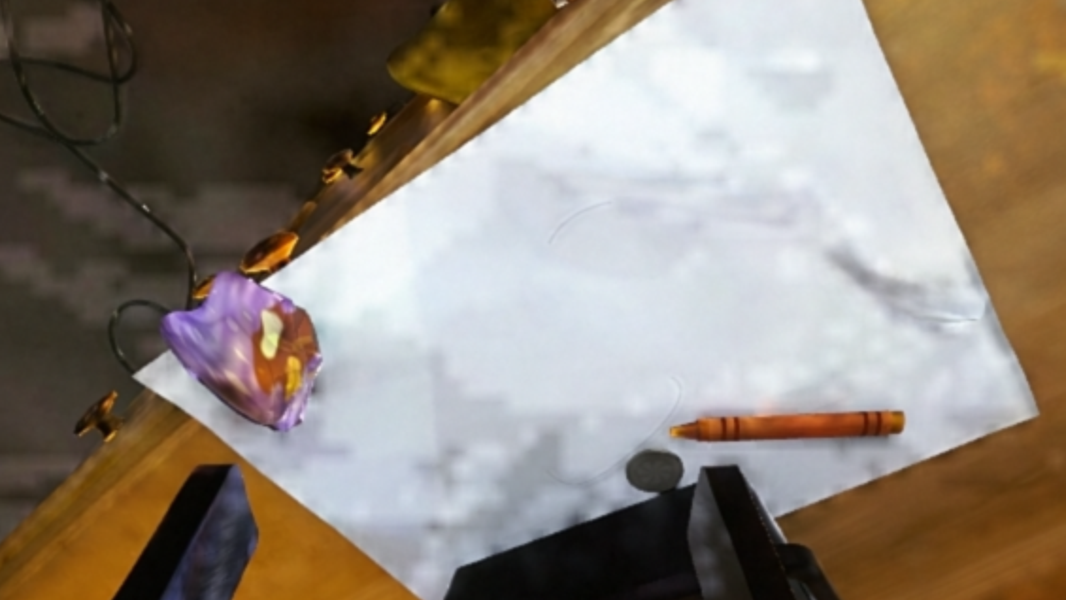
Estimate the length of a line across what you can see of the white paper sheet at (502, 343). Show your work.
Real span: about 28.0 cm
Opposite edges: (242, 456), (928, 159)
Span in the image = sqrt((928 - 242)^2 + (456 - 159)^2) = 748 px
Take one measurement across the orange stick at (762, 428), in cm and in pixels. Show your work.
Real span: about 8.9 cm
Opposite edges: (670, 432), (905, 422)
Span in the image = sqrt((905 - 670)^2 + (432 - 422)^2) = 235 px
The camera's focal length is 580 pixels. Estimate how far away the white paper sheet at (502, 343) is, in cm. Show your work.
Depth = focal length * real span / span in the image = 580 * 28.0 / 748 = 21.7 cm
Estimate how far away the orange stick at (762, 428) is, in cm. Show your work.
Depth = focal length * real span / span in the image = 580 * 8.9 / 235 = 22.0 cm
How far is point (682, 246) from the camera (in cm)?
19.7
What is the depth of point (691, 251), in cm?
19.8
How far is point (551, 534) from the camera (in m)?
0.258
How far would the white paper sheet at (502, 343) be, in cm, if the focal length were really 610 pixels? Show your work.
Depth = focal length * real span / span in the image = 610 * 28.0 / 748 = 22.8 cm
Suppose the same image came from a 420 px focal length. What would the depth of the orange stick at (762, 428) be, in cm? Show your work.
Depth = focal length * real span / span in the image = 420 * 8.9 / 235 = 15.9 cm
